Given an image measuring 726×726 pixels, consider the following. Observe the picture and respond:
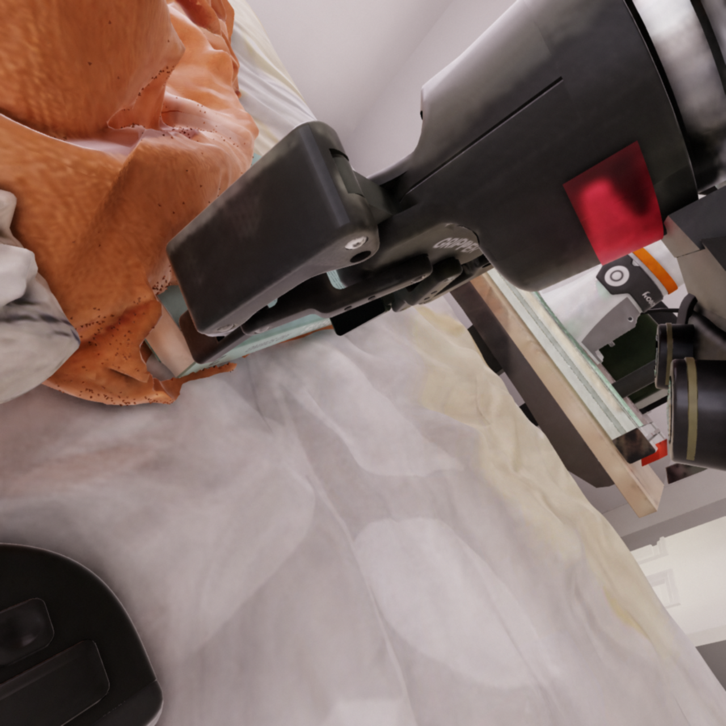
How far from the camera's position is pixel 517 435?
412 mm

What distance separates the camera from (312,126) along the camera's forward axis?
0.085 metres

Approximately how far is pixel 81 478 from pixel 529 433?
421 millimetres

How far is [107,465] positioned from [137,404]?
2.4 cm

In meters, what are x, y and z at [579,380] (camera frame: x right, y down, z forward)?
(0.351, 0.028, 0.641)

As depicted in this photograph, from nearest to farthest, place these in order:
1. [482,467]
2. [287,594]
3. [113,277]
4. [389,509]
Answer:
[113,277]
[287,594]
[389,509]
[482,467]

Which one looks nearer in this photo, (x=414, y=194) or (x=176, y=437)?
(x=414, y=194)

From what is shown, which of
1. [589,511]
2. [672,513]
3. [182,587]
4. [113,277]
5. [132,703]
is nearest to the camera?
[132,703]

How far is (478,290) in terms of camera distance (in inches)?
28.66

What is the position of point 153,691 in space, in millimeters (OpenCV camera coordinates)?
(-49, 76, 92)

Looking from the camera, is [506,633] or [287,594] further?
[506,633]

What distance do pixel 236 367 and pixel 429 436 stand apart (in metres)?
0.153

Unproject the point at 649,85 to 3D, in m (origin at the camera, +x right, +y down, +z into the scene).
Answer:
(0.056, -0.054, 0.078)

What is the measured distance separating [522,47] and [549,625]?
1.027 ft

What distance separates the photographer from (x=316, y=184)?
0.085 meters

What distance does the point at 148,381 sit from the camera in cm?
14.3

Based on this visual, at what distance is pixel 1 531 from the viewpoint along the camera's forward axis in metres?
0.118

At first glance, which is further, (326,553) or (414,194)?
(326,553)

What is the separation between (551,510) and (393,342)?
19.6 centimetres

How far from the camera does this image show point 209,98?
27.2 cm

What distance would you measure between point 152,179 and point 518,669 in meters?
0.266

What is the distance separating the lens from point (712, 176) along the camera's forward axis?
3.72 inches

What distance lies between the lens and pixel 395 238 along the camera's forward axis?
0.364ft
